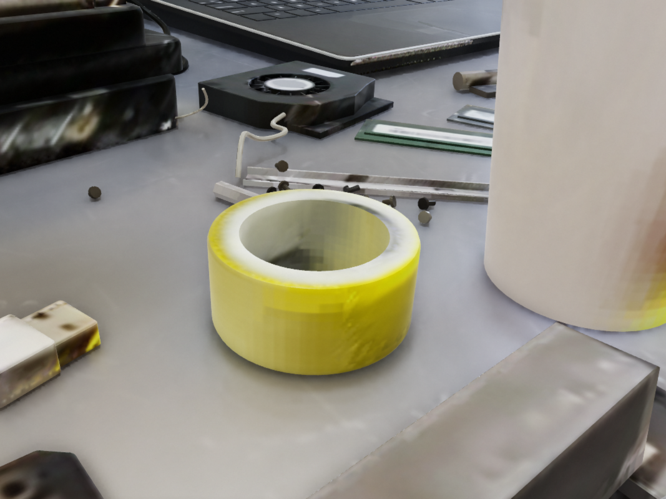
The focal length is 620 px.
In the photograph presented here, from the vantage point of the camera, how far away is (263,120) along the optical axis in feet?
0.882

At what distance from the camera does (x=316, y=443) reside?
4.62 inches

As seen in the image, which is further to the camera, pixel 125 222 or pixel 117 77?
pixel 117 77

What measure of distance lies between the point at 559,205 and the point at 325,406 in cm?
6.8

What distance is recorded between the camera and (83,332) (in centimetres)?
13.4

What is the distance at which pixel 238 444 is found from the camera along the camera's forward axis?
0.116 meters

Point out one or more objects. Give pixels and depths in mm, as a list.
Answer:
- metal hinge [471, 81]: 336 mm
- white usb cable [11, 368]: 120 mm
- black cooling fan [327, 105]: 269 mm
- green ram stick [441, 140]: 262 mm
- yellow white tape roll [316, 319]: 125 mm

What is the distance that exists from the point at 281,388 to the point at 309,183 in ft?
0.340

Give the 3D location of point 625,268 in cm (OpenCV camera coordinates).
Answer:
(6.6, 0.4, 14.1)

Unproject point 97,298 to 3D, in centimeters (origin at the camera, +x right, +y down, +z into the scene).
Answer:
(-5.9, 1.2, 15.5)

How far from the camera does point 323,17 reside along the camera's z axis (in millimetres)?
431

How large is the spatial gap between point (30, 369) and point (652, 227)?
13.3cm

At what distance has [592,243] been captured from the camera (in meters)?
0.140

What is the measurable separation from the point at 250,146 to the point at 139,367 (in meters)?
0.137

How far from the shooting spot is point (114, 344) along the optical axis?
0.140m

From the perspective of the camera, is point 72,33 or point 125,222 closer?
point 125,222

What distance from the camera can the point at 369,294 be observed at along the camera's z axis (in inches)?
4.96

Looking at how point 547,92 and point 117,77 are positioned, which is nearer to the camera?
point 547,92
